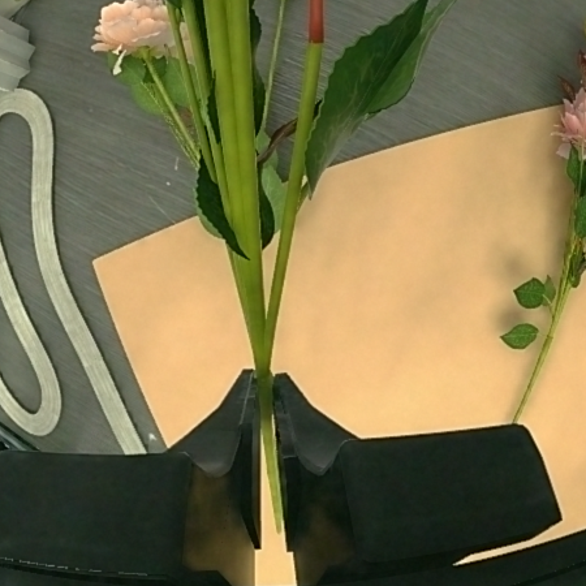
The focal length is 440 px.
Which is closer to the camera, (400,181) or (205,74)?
(205,74)

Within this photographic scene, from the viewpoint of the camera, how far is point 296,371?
349 mm

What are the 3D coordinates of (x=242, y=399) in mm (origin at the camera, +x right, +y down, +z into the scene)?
(-13, 28, 112)

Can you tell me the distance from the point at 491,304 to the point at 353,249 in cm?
12.0

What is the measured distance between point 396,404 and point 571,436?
0.588ft

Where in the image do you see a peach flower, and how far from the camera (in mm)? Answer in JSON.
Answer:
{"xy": [134, 47], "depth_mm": 247}

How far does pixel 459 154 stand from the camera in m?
0.309

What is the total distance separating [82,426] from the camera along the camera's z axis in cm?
38.4

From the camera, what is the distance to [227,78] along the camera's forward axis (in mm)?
63

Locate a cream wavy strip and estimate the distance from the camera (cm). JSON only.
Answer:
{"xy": [27, 336], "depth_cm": 36.9}

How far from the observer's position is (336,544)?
4.1 cm

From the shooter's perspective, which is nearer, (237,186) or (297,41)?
(237,186)

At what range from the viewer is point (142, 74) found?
0.855 ft

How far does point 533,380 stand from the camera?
0.313 metres

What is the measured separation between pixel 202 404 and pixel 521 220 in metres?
0.306

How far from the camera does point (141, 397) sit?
37.1 centimetres

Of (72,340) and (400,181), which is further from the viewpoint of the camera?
(72,340)

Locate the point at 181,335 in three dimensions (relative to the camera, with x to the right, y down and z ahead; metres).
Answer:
(-0.093, 0.035, 0.354)

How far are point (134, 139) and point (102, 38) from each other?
0.344 feet
